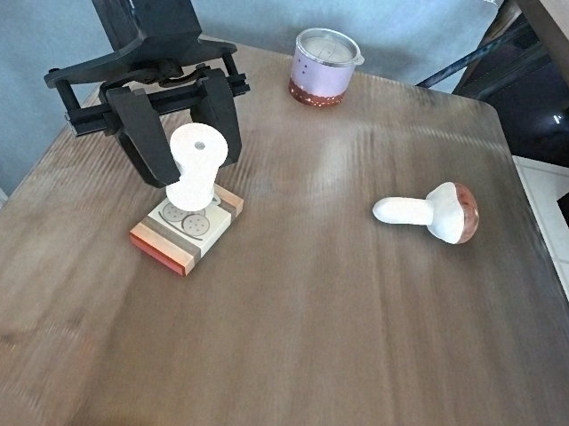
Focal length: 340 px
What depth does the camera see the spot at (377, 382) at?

approx. 22.1 centimeters

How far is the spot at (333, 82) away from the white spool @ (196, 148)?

approx. 21.8 centimeters

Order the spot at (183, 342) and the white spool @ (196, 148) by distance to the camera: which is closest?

the white spool @ (196, 148)

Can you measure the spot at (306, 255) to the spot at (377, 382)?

approx. 9.9 centimeters

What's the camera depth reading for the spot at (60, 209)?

approx. 25.0 centimeters

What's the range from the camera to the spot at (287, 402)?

approx. 20.5 centimeters

